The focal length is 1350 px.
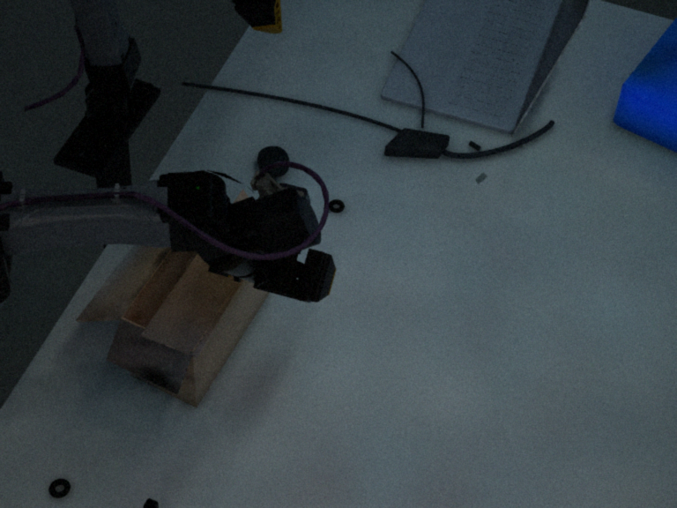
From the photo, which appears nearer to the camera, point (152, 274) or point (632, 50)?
point (152, 274)

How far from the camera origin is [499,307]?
6.358 ft

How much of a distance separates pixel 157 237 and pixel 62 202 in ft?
0.354

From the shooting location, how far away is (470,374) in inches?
73.14

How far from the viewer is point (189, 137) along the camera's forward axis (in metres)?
2.127

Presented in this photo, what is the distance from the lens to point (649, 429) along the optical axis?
181.6 cm

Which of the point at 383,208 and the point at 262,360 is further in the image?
the point at 383,208

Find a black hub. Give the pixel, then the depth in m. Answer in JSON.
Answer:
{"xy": [407, 142], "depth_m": 2.113}

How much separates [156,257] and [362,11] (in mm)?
748

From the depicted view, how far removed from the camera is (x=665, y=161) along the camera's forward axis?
7.060 feet

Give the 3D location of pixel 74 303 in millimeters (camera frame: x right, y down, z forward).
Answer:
(-372, 70, 1898)

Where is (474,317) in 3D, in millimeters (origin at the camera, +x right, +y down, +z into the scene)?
(194, 90, 1924)

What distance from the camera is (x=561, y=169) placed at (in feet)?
6.978

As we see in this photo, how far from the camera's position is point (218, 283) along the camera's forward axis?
1763mm

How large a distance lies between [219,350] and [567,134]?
724 millimetres

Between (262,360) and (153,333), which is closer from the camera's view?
(153,333)

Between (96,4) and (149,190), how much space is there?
557 millimetres

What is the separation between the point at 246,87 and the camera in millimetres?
2209
